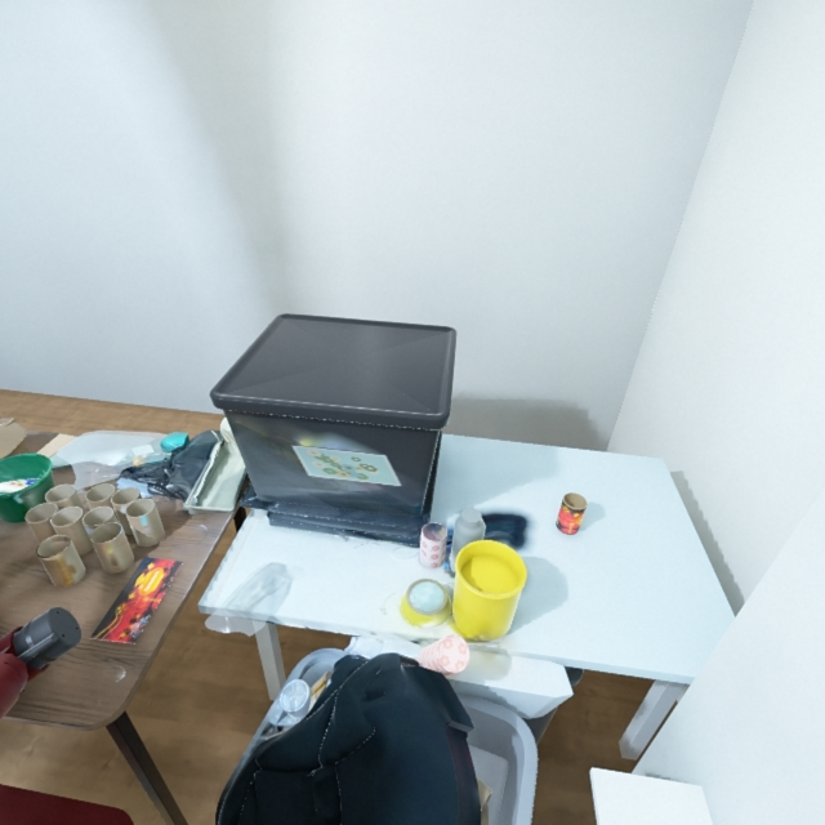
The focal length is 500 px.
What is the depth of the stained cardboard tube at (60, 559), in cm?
105.6
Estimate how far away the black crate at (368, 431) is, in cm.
102.9
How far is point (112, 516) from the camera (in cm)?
111.4
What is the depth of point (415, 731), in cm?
86.5
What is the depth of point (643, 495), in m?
1.464
